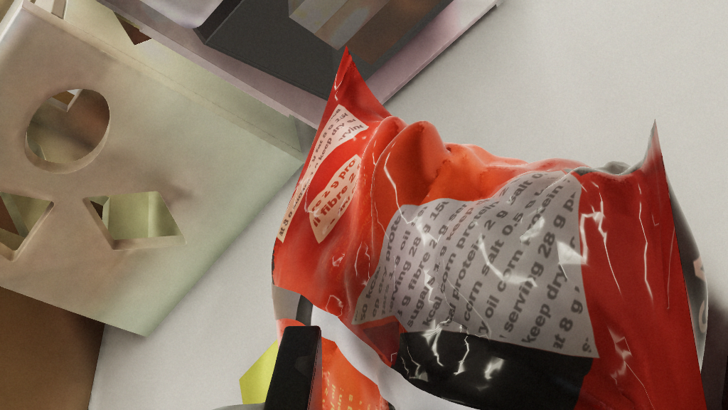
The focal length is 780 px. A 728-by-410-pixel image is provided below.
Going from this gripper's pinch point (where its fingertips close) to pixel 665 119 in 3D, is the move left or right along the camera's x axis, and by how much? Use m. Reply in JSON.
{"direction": "right", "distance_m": 0.057}

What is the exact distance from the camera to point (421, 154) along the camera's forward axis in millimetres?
180

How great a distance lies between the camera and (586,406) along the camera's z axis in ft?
0.490

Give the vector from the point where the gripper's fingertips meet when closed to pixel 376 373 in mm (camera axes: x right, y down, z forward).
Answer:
(-29, 8, 5)

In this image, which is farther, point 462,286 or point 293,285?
point 293,285

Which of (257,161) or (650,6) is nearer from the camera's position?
(650,6)

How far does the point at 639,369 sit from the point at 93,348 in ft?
1.305

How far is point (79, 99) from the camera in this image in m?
0.476

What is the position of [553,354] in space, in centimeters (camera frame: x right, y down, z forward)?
(3.6, 2.9, 14.9)

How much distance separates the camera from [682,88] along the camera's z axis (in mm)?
227

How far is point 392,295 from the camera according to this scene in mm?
170

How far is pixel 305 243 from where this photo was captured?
0.733 feet

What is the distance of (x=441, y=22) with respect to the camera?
332 mm

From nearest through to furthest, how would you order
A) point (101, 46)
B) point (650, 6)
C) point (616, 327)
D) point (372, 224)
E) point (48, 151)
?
point (616, 327) < point (372, 224) < point (650, 6) < point (101, 46) < point (48, 151)

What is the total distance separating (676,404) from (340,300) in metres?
0.089

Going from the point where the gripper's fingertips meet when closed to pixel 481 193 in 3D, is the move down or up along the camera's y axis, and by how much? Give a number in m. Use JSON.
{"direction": "up", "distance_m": 0.032}

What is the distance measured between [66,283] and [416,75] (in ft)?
0.678

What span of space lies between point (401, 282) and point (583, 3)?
6.10 inches

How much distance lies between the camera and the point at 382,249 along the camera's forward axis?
177 millimetres

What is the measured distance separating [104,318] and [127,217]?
8.2cm

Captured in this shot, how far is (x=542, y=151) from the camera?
260 mm

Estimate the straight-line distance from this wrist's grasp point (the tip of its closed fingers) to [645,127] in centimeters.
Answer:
9.8

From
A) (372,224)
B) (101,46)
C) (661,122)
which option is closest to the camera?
(372,224)

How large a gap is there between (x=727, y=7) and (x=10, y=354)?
39.4 cm

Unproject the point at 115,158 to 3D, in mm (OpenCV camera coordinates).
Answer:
(-113, -21, 354)

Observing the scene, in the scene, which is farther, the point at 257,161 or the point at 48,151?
the point at 48,151

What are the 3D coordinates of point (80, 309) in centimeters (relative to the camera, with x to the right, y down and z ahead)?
(-14.8, 5.5, 40.7)
